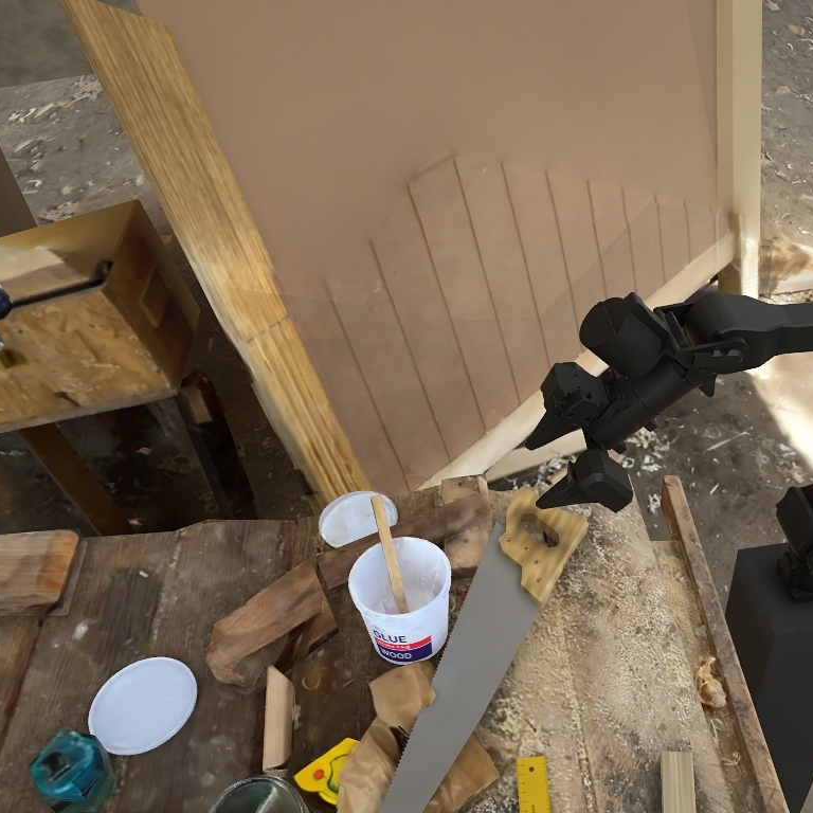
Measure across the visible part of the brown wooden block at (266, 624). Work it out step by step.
True size ≈ 10.1 cm
Endpoints: (248, 599), (294, 664)
Size in pixels = sqrt((294 - 248)^2 + (664 - 599)^2) = 80 px
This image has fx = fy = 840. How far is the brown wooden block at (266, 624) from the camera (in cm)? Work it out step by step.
Distance from the camera = focal length * true size / size in pixels = 840 * 10.1 / 80 = 106.0 cm
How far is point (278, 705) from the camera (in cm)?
97.2
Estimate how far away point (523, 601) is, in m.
1.087
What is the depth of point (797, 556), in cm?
103.3
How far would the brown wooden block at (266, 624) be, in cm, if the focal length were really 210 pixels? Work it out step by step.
Distance from the camera = focal length * true size / size in pixels = 210 * 10.1 / 80 = 26.5 cm
